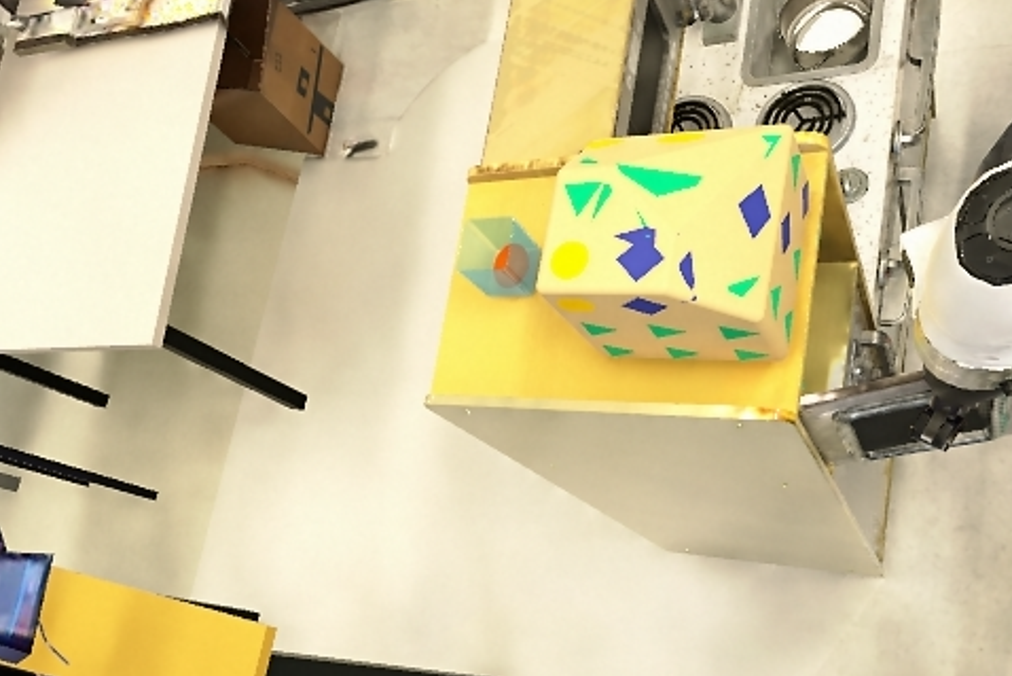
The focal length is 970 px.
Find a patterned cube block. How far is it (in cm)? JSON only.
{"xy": [716, 198], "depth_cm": 79.8}
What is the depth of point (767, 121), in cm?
140.3
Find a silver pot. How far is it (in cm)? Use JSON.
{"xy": [841, 28], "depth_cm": 146.6}
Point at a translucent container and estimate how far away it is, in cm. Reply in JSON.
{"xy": [475, 238], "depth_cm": 104.0}
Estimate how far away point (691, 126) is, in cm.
147.7
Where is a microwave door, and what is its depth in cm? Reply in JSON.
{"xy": [646, 87], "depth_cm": 117.7}
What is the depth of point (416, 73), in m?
2.54
